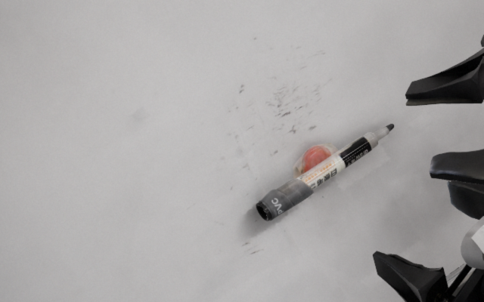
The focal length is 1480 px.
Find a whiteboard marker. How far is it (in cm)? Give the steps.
Pixel: (328, 156)
Edges: (310, 147), (332, 177)
Span in the image = √((332 − 310)² + (177 − 147)²) = 37 px
True span ≈ 3.1 cm
Depth = focal length × true span / span in the image = 1480 × 3.1 / 37 = 124.0 cm
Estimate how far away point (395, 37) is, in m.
1.24
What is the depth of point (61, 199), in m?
1.12
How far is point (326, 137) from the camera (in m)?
1.23
